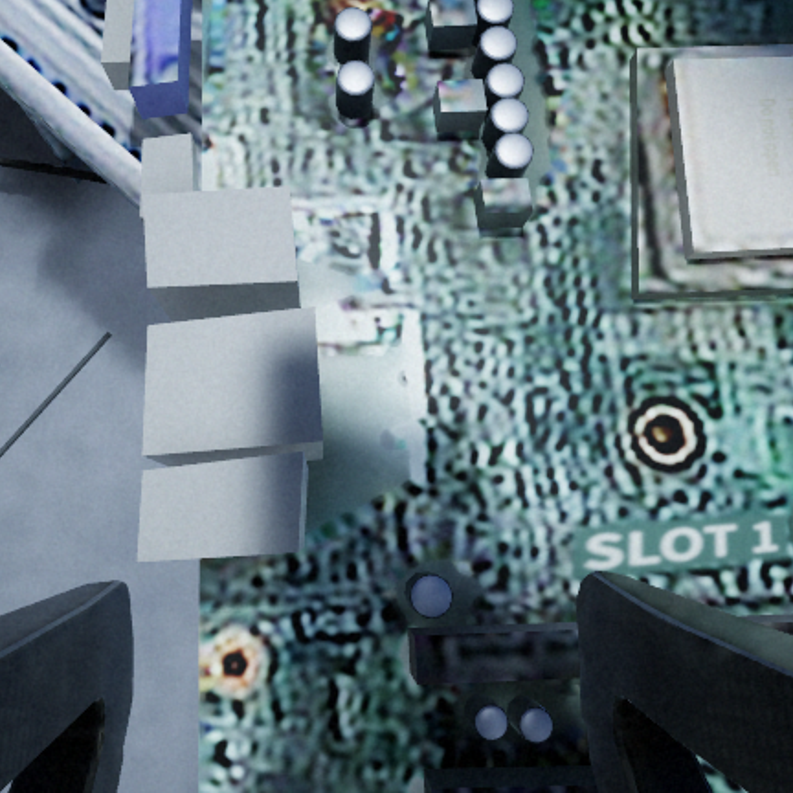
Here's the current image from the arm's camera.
<question>Compute the distance along the gripper's forward axis from the finger tips to the point at (727, 290).
1. 119 mm 2. 59 mm</question>
<answer>2. 59 mm</answer>
<question>gripper-frame offset to the point at (465, 111)?
1. 21 mm to the right, 55 mm up, 69 mm forward 2. 21 mm to the left, 55 mm down, 69 mm forward 3. 21 mm to the left, 55 mm up, 69 mm forward 4. 21 mm to the right, 55 mm down, 69 mm forward</question>
<answer>1. 21 mm to the right, 55 mm up, 69 mm forward</answer>
<question>Distance and direction, both horizontal and vertical, from the gripper's aim to the point at (727, 290)?
1. 65 mm to the left, 26 mm up 2. 65 mm to the left, 26 mm down 3. 65 mm to the right, 26 mm up 4. 65 mm to the right, 26 mm down</question>
<answer>3. 65 mm to the right, 26 mm up</answer>
